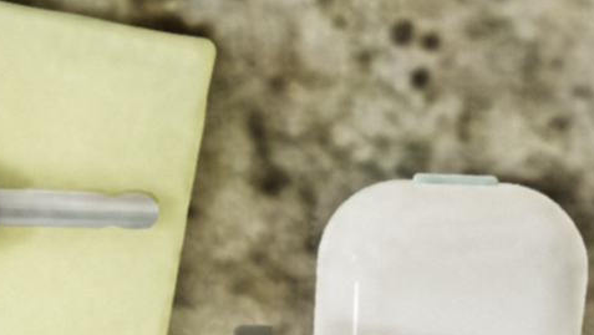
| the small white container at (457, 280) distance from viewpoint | 164 mm. |
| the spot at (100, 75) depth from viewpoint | 158 mm. |
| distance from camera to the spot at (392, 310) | 165 mm. |
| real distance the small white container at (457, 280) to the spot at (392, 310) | 11 mm. |
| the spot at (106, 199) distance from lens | 159 mm. |
